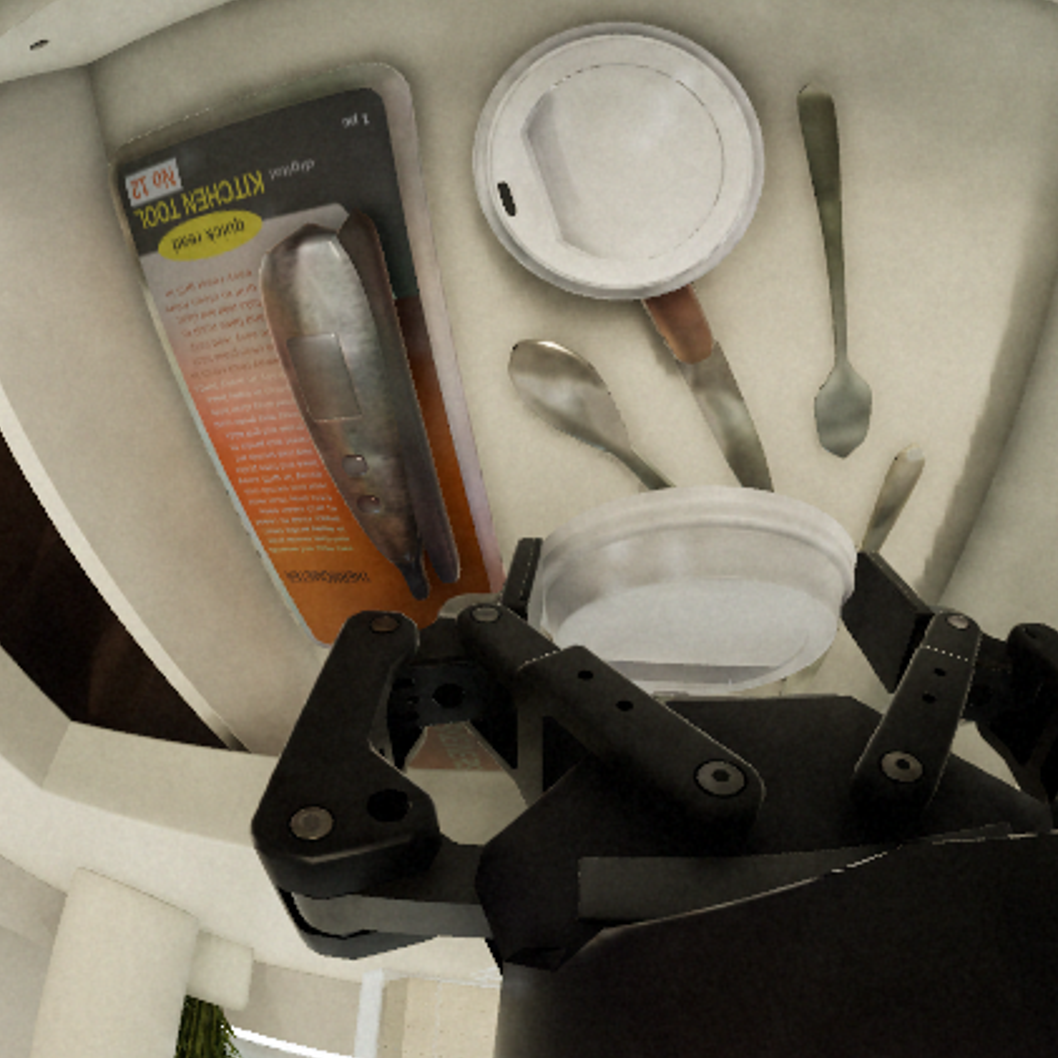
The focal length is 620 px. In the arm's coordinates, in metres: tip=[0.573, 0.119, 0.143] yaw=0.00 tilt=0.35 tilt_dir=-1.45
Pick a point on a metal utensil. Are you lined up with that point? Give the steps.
Metal utensil: at (541, 388)
Where the gripper would land: (662, 398)
Error right in the image: about -0.047 m
Error up in the image: about 0.006 m
Image right, in the arm's axes = (cos(yaw), sin(yaw)) = (cos(0.00), sin(0.00)) = (1.000, 0.000)
Image up, in the arm's axes = (-sin(yaw), cos(yaw)) = (0.000, 1.000)
Move = error right * image right + error up * image up = -0.047 * (1.000, 0.000) + 0.006 * (0.000, 1.000) = (-0.047, 0.006) m
New position = tip + move = (0.573, 0.119) + (-0.047, 0.006) = (0.526, 0.125) m
Distance to move = sqrt((-0.047)^2 + 0.006^2) = 0.047 m
Lined up (within 0.02 m)? 0.047 >= 0.02, so no
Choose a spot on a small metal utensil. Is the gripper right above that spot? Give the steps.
Small metal utensil: at (848, 430)
Where the gripper would land: (662, 398)
Error right in the image: about 0.080 m
Error up in the image: about -0.009 m
Image right, in the arm's axes = (cos(yaw), sin(yaw)) = (cos(0.00), sin(0.00)) = (1.000, 0.000)
Image up, in the arm's axes = (-sin(yaw), cos(yaw)) = (0.000, 1.000)
Move = error right * image right + error up * image up = 0.080 * (1.000, 0.000) + (-0.009) * (0.000, 1.000) = (0.080, -0.009) m
New position = tip + move = (0.573, 0.119) + (0.080, -0.009) = (0.653, 0.110) m
Distance to move = sqrt(0.080^2 + (-0.009)^2) = 0.081 m
Lined up (within 0.02 m)? 0.081 >= 0.02, so no
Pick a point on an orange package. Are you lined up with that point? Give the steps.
Orange package: at (350, 345)
Where the gripper would land: (662, 398)
Error right in the image: about -0.113 m
Error up in the image: about 0.032 m
Image right, in the arm's axes = (cos(yaw), sin(yaw)) = (cos(0.00), sin(0.00)) = (1.000, 0.000)
Image up, in the arm's axes = (-sin(yaw), cos(yaw)) = (0.000, 1.000)
Move = error right * image right + error up * image up = -0.113 * (1.000, 0.000) + 0.032 * (0.000, 1.000) = (-0.113, 0.032) m
New position = tip + move = (0.573, 0.119) + (-0.113, 0.032) = (0.460, 0.151) m
Distance to move = sqrt((-0.113)^2 + 0.032^2) = 0.117 m
Lined up (within 0.02 m)? 0.117 >= 0.02, so no
